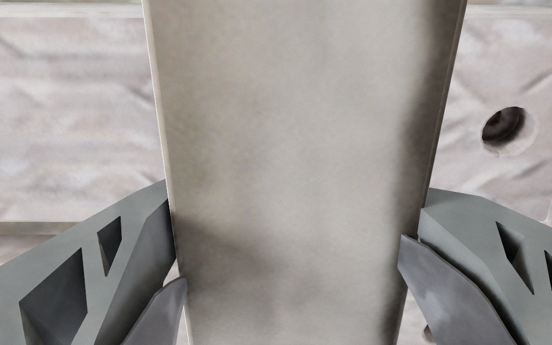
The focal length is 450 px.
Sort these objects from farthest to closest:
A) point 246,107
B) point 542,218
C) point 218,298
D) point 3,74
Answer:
point 542,218
point 3,74
point 218,298
point 246,107

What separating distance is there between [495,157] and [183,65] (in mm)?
117

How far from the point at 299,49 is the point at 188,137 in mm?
21

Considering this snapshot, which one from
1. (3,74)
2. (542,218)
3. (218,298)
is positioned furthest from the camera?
(542,218)

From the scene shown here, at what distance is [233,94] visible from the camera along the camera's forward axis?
0.209ft

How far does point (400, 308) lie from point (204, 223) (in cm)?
4.2

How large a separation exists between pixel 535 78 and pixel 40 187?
6.24 inches

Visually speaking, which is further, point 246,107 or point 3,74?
point 3,74

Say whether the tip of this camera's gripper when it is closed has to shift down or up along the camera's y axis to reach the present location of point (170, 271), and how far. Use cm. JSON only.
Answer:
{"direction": "down", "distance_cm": 2.9}

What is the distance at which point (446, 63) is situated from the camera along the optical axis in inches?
2.41

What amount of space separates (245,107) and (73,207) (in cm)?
11.0

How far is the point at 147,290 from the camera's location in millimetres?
70

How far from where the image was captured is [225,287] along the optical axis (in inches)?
3.29

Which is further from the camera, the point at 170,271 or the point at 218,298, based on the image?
the point at 170,271

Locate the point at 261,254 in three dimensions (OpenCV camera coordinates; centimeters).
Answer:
(-0.3, 1.4, 7.9)

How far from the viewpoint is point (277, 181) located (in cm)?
7.1

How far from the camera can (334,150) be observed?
2.69 inches

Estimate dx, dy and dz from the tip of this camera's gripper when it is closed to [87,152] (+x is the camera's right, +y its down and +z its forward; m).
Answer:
(-0.064, -0.014, 0.053)

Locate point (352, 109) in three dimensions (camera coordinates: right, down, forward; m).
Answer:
(0.011, -0.009, 0.065)

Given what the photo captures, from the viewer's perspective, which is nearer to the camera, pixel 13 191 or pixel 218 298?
pixel 218 298

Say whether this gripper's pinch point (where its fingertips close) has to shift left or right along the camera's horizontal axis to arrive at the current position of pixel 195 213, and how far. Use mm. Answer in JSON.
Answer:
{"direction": "left", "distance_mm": 18}

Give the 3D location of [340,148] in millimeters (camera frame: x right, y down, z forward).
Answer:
(10, -4, 68)

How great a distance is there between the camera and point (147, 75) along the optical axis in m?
0.130

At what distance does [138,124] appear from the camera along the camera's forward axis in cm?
13.7

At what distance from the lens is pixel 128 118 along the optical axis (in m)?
0.136

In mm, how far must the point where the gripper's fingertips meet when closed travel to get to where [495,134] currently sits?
96

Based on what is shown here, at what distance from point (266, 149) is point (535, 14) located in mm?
100
